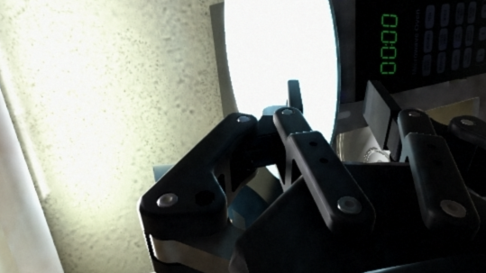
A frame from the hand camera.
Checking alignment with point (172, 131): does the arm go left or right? left
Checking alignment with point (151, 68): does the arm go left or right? left
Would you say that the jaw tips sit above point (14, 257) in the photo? yes
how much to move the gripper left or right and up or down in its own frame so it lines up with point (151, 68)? 245 mm left, 107 mm down
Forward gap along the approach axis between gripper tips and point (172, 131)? about 317 mm
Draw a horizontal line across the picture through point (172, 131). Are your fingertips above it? yes
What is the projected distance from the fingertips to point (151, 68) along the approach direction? about 330 mm
